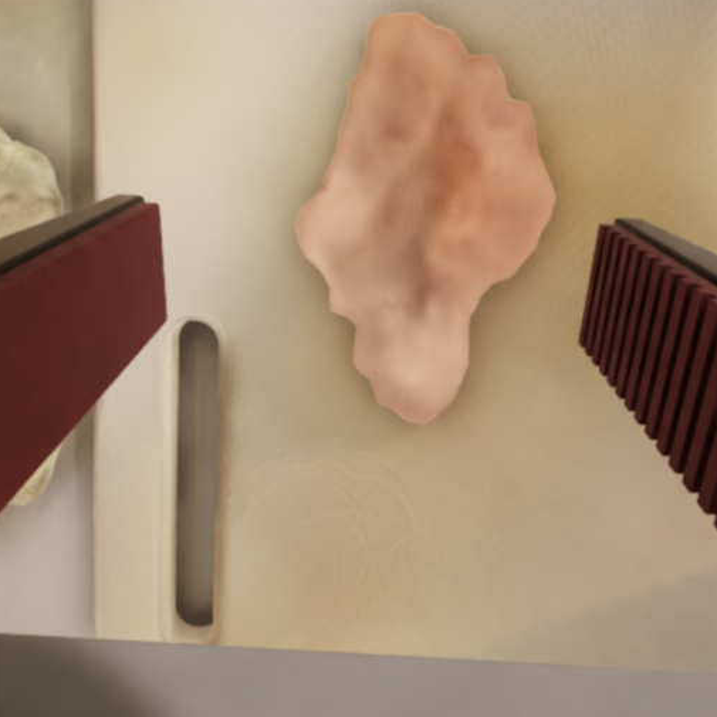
Operator: Need to know the nearer one: the pink meat scrap at (464,215) or point (371,645).
Robot: the pink meat scrap at (464,215)
Operator: From where the camera sits, does point (77,396) lie nearer than point (594,9)? True or false?
Robot: true
Operator: How far is point (286,19) from where the picture was taken?
Robot: 17.3 centimetres
Operator: please estimate depth for point (243,2)
Robot: 17.2 centimetres
Operator: How do point (24,462) and point (149,517) compare, which is closer to the camera?
Robot: point (24,462)
